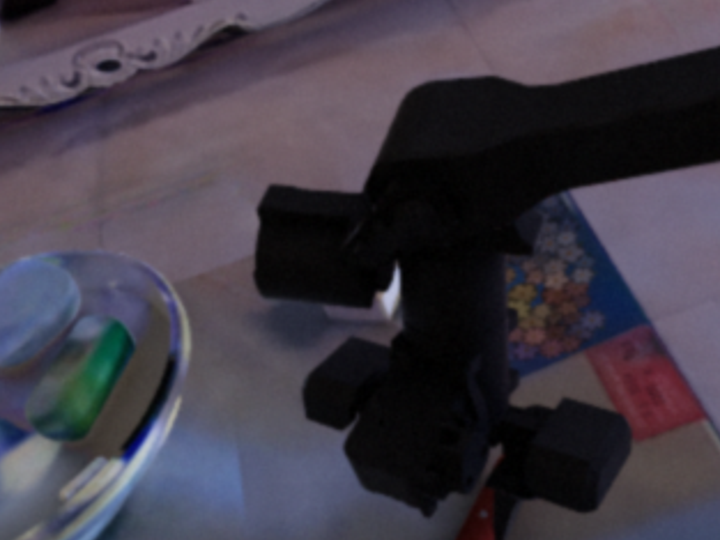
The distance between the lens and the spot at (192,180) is 77 inches.
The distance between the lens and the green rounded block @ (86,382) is 29 inches.
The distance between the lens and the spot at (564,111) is 17 inches.
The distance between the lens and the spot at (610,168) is 17 inches.
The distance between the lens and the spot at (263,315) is 35 inches.
